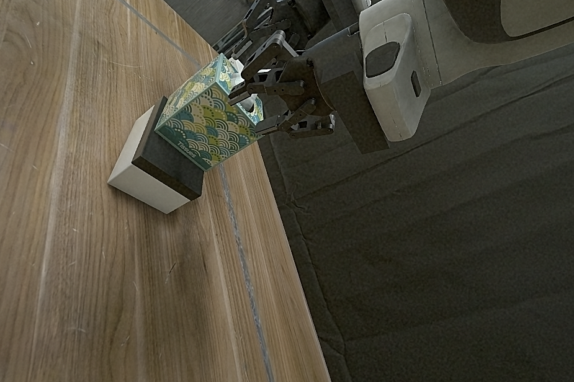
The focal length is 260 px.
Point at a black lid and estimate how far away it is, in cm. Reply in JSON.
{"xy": [190, 178], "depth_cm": 41.1}
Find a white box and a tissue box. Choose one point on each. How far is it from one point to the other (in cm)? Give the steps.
White box: at (143, 183), depth ~ 38.6 cm
Tissue box: at (203, 99), depth ~ 35.8 cm
Offset in the image plane ~ 15.3 cm
Depth offset = 38.6 - 35.8 = 2.8 cm
Straight-line distance = sqrt(offset in the image plane**2 + depth offset**2) = sqrt(15.3**2 + 2.8**2) = 15.6 cm
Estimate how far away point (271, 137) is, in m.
0.95
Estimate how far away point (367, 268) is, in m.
0.67
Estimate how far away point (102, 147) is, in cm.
40.2
